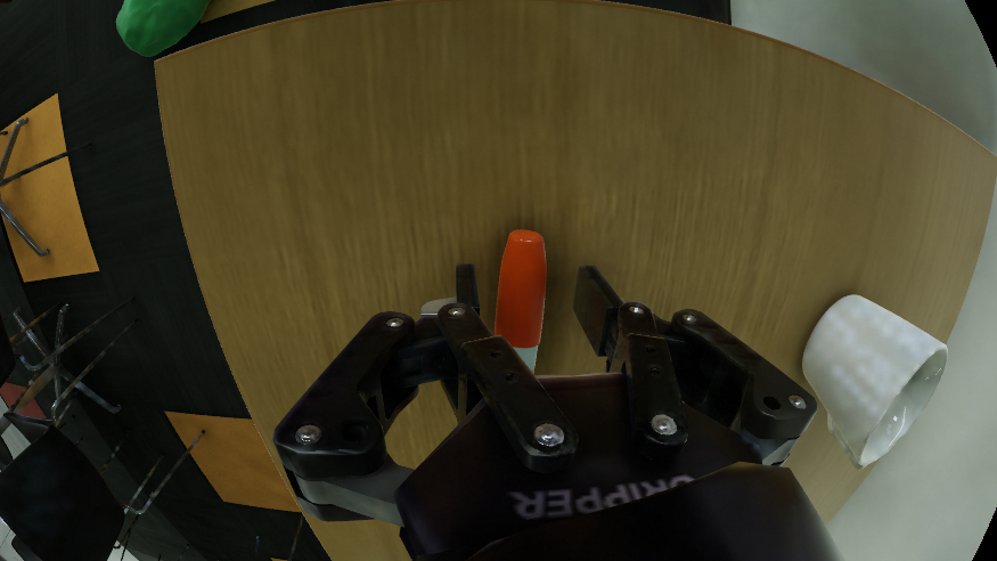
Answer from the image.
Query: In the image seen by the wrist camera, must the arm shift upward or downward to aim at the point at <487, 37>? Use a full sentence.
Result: In this camera frame, the fingers aim at the point at <487, 37> once they move up.
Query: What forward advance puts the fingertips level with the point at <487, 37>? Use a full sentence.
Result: The axial distance from the jaws to the point at <487, 37> is 0.014 m.
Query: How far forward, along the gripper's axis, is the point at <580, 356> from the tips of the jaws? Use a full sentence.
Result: The forward distance from the fingertips along the gripper's axis to the point at <580, 356> is 0.014 m.
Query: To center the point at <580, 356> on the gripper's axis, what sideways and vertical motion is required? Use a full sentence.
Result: Before approaching the point at <580, 356>, the arm must first move 0.037 m to the right and 0.050 m down.
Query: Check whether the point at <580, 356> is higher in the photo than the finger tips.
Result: No.
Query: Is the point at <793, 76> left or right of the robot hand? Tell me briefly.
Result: The point at <793, 76> is positioned to the gripper's right.
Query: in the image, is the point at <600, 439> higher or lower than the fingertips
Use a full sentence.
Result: In the image, the point at <600, 439> appears lower than the fingertips.
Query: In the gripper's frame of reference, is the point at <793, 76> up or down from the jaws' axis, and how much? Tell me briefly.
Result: Move the gripper 0.111 m up.
